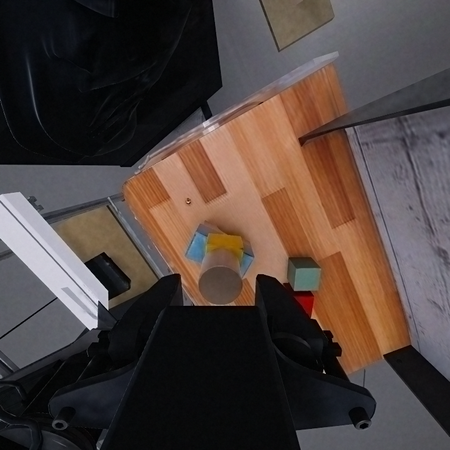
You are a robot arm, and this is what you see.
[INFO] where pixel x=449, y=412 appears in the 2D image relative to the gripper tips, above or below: below
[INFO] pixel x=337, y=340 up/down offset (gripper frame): down: 0.17 meters
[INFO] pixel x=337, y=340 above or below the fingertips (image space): below
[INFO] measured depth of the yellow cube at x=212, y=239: 0.17 meters
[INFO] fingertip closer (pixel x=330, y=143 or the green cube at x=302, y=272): the green cube at x=302, y=272
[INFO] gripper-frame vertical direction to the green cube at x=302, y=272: down
